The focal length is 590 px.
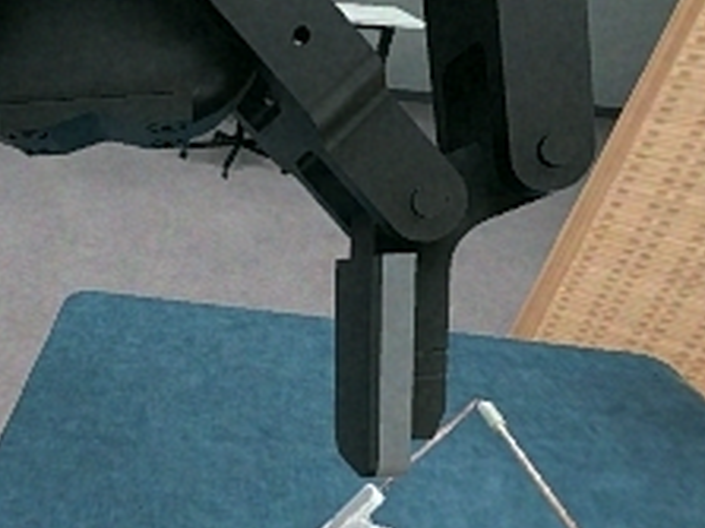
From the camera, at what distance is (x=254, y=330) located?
0.675 metres

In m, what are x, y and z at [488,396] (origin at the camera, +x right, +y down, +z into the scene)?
(0.119, 0.141, 0.670)

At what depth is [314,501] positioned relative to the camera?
0.471 m

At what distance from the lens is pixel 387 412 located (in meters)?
0.101

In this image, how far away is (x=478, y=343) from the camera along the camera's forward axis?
0.766m

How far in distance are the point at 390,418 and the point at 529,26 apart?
6.0cm

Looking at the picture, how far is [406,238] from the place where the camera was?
0.334 feet

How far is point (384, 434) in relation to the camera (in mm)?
101

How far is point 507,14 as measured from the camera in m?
0.106

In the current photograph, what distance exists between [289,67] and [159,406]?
1.588 feet

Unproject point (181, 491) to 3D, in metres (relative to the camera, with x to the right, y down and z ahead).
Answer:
(-0.133, 0.180, 0.436)

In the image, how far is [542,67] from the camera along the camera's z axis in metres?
0.107

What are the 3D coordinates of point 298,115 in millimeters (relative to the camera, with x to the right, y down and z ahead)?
(-10, -21, 96)

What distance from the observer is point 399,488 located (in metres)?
0.513
